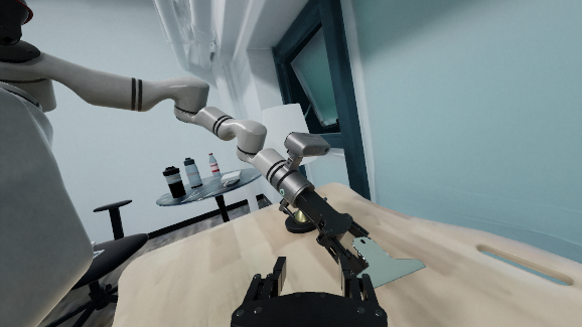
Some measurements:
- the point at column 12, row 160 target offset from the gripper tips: left by 30.8 centimetres, up by 9.8 centimetres, forward by 2.2 centimetres
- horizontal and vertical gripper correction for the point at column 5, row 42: left by 31.7 centimetres, up by 21.9 centimetres
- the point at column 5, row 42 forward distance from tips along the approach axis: 2.5 centimetres
